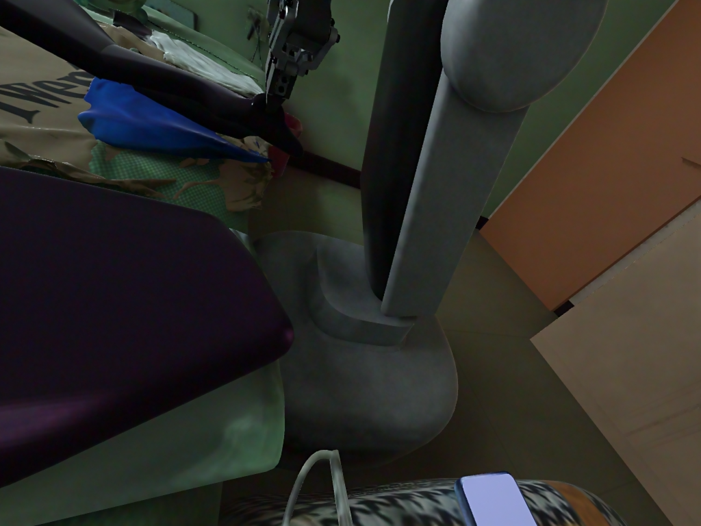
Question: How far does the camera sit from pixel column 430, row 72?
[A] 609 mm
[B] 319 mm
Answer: [B] 319 mm

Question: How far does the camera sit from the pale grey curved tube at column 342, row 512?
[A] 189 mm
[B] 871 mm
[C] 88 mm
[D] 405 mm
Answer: [A] 189 mm

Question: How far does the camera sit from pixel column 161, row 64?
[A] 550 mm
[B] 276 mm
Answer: [B] 276 mm

